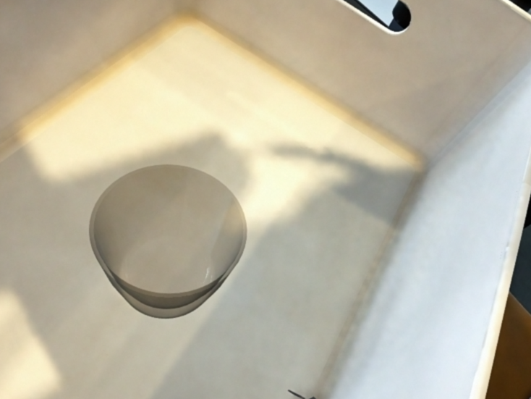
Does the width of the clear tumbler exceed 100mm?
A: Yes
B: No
B
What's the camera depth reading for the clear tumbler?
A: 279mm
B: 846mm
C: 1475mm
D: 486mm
A
